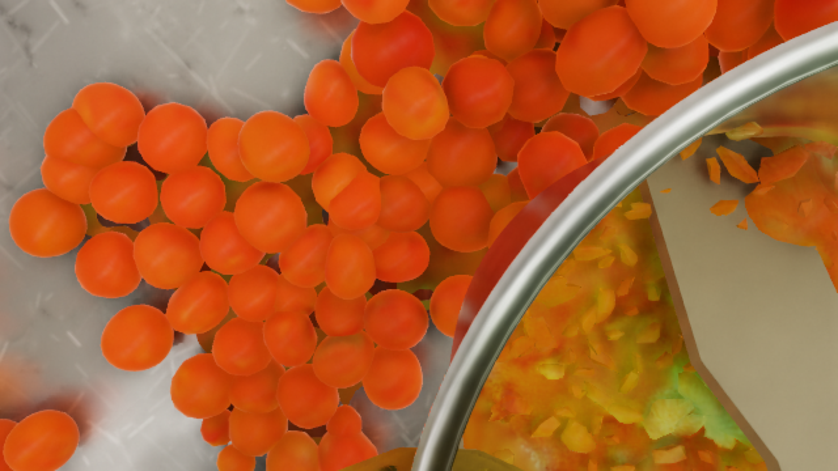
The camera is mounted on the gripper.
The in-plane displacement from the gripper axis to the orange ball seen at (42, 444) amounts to 187 mm left and 123 mm down.
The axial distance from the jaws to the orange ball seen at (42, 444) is 124 mm.
